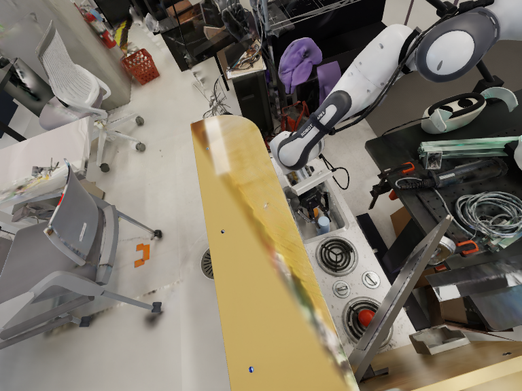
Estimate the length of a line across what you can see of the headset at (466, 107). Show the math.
Real size ≈ 9.1 cm
Edge pixels: (462, 93), (471, 121)
Apparent size = sqrt((471 - 462)^2 + (121 - 93)^2) = 29 px
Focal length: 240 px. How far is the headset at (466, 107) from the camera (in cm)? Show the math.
Depth = focal length * real size / apparent size = 240 * 9.1 / 29 = 75.3 cm
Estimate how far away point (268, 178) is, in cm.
50.6
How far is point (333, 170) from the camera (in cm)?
77.7
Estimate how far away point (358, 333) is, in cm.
68.3
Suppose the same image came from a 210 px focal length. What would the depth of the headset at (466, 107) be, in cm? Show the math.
Depth = focal length * real size / apparent size = 210 * 9.1 / 29 = 65.9 cm
